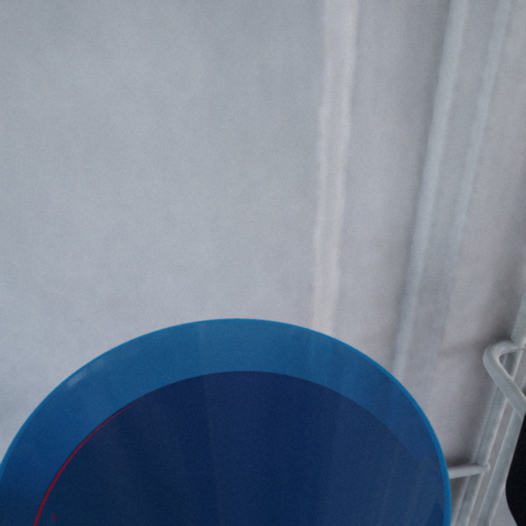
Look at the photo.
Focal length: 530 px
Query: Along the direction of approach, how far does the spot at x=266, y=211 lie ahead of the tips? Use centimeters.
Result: 6.2cm.
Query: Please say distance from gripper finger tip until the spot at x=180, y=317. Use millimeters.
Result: 69mm.
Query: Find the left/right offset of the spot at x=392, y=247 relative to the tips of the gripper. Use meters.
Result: Right: 0.043m.
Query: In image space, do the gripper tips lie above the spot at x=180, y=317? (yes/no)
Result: No.
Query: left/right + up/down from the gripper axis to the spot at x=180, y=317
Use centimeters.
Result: Left: 2.3cm / down: 1.9cm.
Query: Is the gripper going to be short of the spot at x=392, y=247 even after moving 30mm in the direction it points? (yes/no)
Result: Yes.
